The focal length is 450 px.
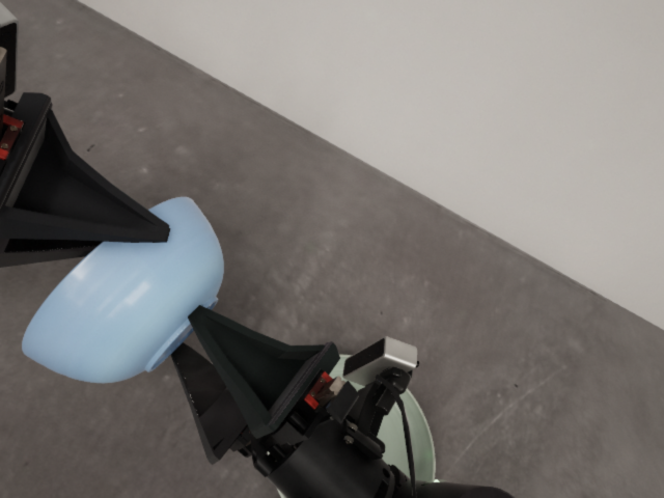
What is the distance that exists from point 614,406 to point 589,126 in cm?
42.5

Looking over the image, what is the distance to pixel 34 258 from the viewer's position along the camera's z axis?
0.22 meters

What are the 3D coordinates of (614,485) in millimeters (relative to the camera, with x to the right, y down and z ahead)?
(384, 321, 629)

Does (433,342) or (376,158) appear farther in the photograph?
(376,158)

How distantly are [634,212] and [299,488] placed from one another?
0.69 meters

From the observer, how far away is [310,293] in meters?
0.61

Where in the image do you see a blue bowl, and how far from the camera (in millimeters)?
(110,292), 223 millimeters

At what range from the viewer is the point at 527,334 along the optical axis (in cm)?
72.3

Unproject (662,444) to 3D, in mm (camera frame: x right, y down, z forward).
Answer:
(500, 297, 705)

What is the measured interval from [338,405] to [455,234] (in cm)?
61.7

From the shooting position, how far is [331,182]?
742 millimetres

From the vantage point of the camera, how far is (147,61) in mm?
732

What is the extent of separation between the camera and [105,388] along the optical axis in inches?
17.68

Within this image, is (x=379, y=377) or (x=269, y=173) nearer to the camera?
(x=379, y=377)

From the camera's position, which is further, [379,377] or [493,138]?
[493,138]

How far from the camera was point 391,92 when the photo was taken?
0.70 metres

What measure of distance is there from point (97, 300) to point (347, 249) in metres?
0.48

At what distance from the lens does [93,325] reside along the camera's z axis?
0.22 meters
